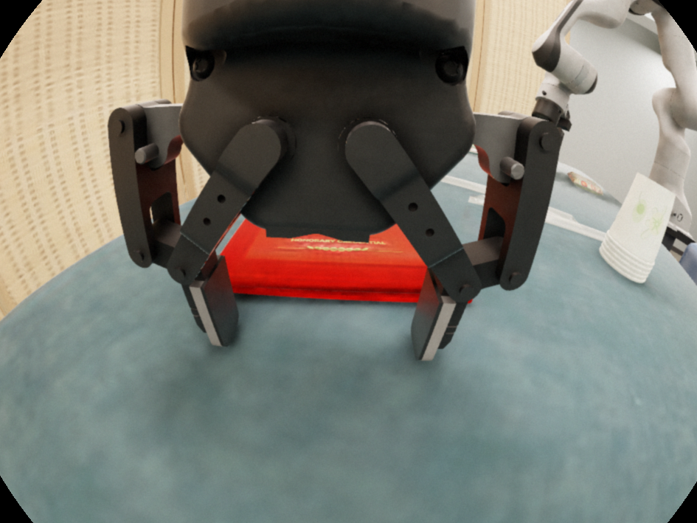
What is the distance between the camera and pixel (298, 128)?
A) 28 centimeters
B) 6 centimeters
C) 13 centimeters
B) 6 centimeters
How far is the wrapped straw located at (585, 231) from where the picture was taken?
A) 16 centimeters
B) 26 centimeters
B) 26 centimeters
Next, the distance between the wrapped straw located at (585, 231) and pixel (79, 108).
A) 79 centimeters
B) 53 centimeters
A) 79 centimeters
